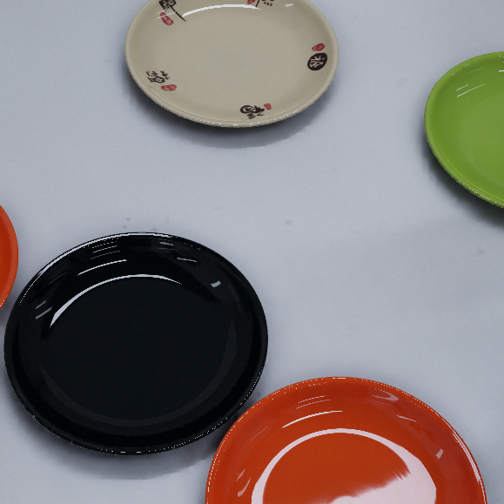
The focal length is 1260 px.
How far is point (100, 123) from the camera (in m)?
0.85
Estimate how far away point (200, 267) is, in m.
0.77
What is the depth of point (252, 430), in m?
0.70
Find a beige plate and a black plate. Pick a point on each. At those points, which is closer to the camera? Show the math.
Beige plate: pixel (261, 47), depth ≈ 90.7 cm
Black plate: pixel (171, 375), depth ≈ 72.7 cm
Compare the depths: 72.7 < 90.7
Answer: black plate
